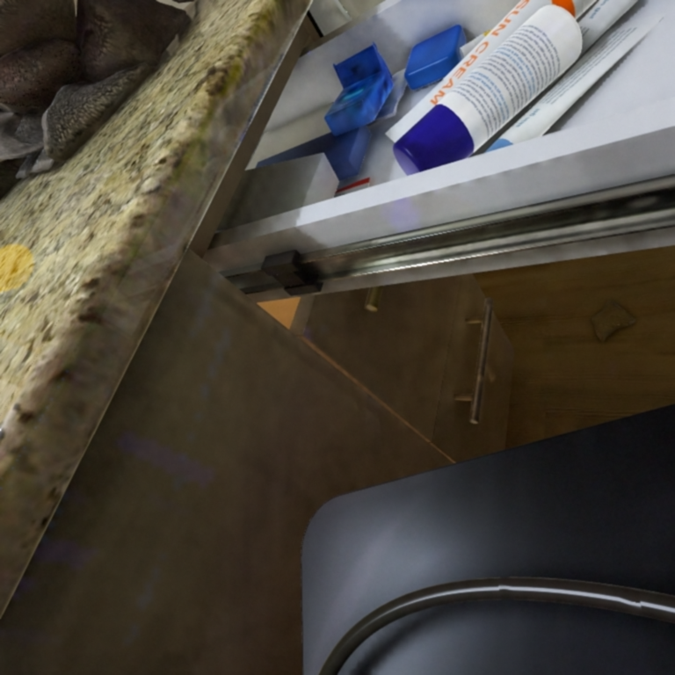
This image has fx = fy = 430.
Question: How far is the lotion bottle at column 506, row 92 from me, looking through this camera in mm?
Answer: 253mm or so.

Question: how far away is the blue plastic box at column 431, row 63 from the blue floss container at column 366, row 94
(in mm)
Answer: About 57mm, straight-line.

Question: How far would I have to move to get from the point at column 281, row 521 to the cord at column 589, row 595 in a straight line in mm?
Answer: Around 248mm, point to point.

